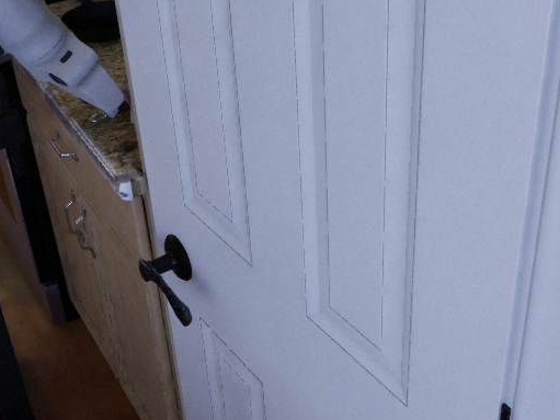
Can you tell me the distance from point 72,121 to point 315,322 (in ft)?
2.359

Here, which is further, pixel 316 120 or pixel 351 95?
pixel 316 120

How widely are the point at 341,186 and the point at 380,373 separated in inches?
7.38

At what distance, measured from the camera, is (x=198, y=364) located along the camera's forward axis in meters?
1.251

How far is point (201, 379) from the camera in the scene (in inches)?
49.94

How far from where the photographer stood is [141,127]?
1096 millimetres

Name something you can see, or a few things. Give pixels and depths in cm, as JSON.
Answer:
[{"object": "light brown cabinet", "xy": [130, 311], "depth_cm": 166.6}]

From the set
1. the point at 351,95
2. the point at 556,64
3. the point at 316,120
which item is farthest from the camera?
the point at 316,120

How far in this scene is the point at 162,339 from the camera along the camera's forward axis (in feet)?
4.991

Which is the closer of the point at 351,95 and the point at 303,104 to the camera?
the point at 351,95

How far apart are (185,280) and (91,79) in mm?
346

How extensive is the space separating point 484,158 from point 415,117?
0.070 metres

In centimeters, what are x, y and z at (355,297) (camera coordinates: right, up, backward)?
(6.9, -8.0, -79.6)

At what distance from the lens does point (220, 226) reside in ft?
3.312

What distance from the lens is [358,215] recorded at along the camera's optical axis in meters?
0.739

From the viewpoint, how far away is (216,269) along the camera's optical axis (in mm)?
1057

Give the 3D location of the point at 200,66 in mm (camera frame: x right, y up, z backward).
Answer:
(-82, 147, -893)

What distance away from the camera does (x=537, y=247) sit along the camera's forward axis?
22.60 inches
